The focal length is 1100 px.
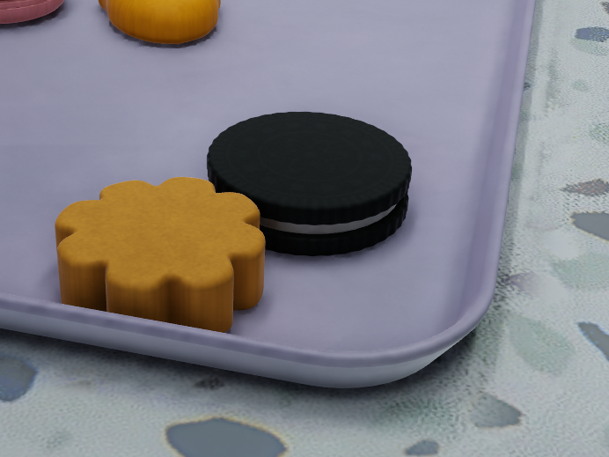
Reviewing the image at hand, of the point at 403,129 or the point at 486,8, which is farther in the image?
the point at 486,8

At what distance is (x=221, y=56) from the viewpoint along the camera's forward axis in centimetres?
32.3

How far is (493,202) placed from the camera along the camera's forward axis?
240 mm

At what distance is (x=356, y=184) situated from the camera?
237 mm

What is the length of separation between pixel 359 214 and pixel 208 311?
0.143 feet

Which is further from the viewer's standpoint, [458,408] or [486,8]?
[486,8]

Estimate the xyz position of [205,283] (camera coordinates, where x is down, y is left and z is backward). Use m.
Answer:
(0.010, 0.018, -0.202)

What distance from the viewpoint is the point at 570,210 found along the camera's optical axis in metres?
0.262

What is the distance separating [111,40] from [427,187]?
0.119 m

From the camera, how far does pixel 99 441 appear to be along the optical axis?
0.619 feet

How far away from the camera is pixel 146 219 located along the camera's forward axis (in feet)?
0.715

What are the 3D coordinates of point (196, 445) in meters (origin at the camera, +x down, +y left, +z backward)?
(0.037, 0.018, -0.189)

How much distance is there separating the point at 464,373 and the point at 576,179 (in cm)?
8.7

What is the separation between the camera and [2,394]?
0.648 ft

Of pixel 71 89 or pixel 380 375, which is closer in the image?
pixel 380 375

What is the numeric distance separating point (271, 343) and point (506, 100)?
0.127m

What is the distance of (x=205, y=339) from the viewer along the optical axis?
0.635 ft
